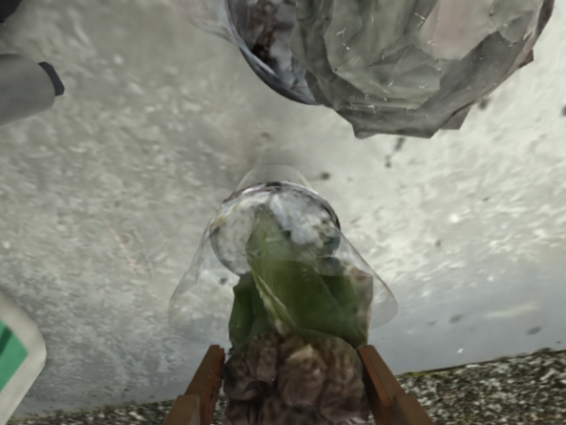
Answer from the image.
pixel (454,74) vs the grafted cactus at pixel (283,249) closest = pixel (454,74)
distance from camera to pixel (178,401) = 9.5 centimetres
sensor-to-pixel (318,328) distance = 13.6 centimetres
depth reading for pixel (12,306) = 37.9 centimetres
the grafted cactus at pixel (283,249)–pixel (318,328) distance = 3.8 centimetres
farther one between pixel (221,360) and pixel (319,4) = pixel (221,360)
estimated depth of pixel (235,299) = 18.4 centimetres
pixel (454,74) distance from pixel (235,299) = 15.3 centimetres
